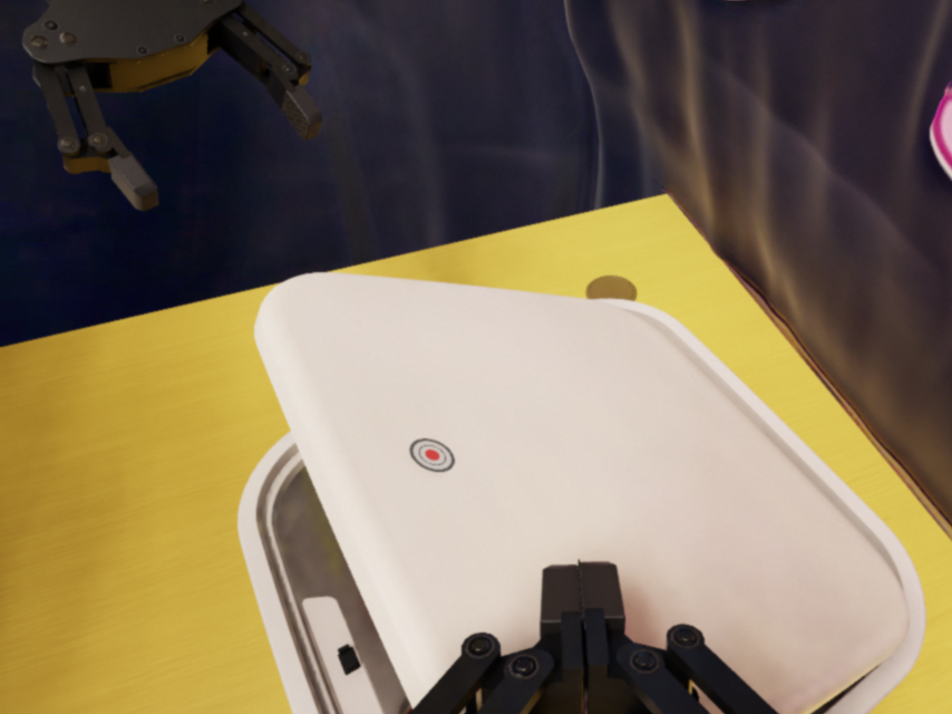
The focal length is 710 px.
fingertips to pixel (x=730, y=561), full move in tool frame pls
5.1 cm right; 3.8 cm down; 4.6 cm forward
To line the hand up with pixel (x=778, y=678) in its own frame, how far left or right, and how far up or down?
5.5 cm right; 4.6 cm down
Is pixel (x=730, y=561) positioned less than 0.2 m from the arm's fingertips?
yes
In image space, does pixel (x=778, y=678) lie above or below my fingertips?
below
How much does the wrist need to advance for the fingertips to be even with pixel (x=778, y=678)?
0.7 cm
